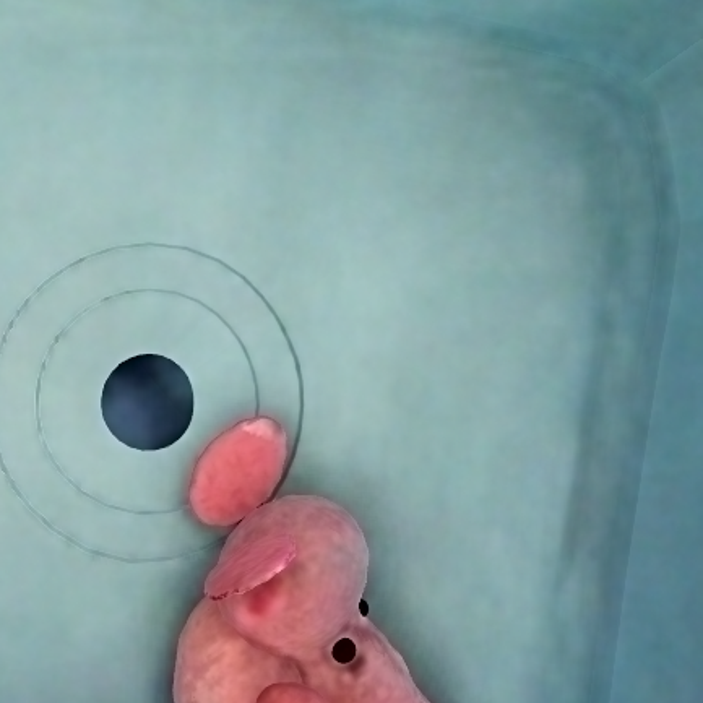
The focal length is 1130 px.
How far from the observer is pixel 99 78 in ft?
0.70

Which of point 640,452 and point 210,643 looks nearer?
point 210,643

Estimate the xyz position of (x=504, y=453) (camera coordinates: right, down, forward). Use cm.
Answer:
(3.0, 2.0, 22.2)

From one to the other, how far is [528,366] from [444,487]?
2.9 cm

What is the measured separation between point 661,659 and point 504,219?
0.09m

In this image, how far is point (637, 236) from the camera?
227 mm

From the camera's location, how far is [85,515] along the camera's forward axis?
0.702ft

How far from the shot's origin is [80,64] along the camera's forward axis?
21.3 cm

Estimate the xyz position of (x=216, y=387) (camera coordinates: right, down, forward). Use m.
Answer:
(-0.026, 0.007, 0.218)

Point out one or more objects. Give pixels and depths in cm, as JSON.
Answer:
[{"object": "pink plush toy", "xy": [252, 646], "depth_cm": 19.9}]

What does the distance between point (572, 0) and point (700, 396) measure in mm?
76

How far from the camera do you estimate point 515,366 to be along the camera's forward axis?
223mm

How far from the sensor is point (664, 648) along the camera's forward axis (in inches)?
7.85

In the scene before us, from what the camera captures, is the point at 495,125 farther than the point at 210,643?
Yes

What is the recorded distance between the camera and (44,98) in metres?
0.21

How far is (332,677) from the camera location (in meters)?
0.20

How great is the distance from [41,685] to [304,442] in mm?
66
